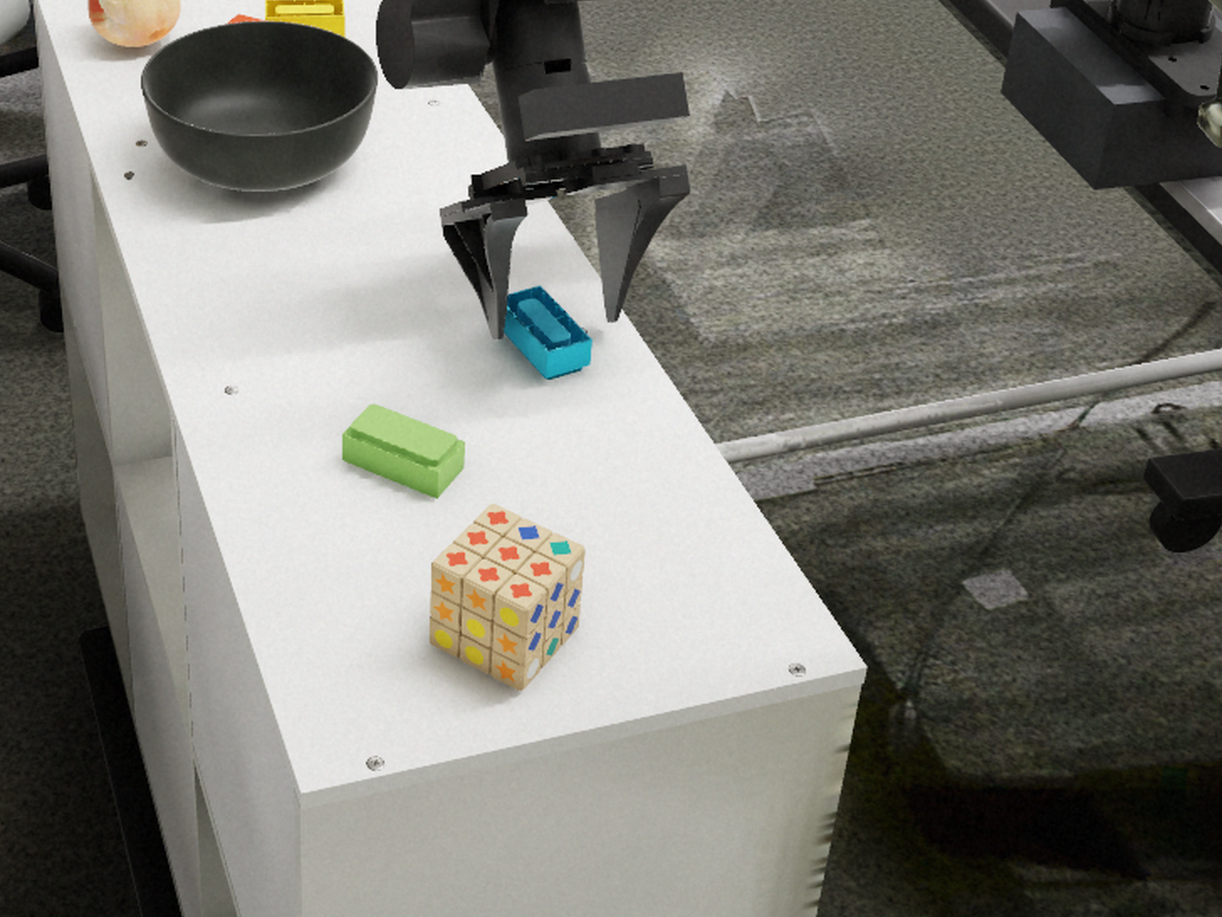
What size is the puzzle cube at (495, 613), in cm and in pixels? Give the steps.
Actual span ≈ 7.8 cm
Edges: (470, 664), (539, 525)
Apparent span = sqrt((539 - 470)^2 + (664 - 525)^2) = 155 px
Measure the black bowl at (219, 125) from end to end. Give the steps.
Actual span ≈ 15.8 cm
Edges: (144, 105), (374, 105)
Apparent span = 374 - 144 = 230 px
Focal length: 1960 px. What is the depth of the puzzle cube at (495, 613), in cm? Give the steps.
Distance = focal length * actual span / apparent span = 1960 * 7.8 / 155 = 98.6 cm
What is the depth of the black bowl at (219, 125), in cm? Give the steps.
Distance = focal length * actual span / apparent span = 1960 * 15.8 / 230 = 134.6 cm
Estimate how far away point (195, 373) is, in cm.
119.8
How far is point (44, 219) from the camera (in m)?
2.639
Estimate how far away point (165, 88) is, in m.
1.419
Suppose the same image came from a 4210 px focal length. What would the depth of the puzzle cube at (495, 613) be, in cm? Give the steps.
Distance = focal length * actual span / apparent span = 4210 * 7.8 / 155 = 211.9 cm
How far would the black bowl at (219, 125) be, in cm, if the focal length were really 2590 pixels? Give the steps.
Distance = focal length * actual span / apparent span = 2590 * 15.8 / 230 = 177.9 cm
